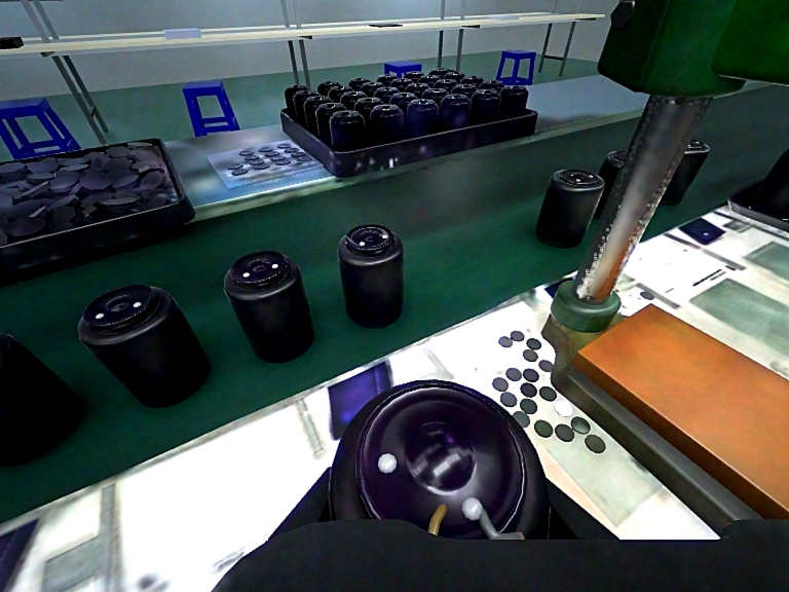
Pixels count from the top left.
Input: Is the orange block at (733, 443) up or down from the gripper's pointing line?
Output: down
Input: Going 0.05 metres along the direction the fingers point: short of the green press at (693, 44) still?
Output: Yes.
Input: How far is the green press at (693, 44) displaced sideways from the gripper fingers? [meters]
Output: right by 0.133
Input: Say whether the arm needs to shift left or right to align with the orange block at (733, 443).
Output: right
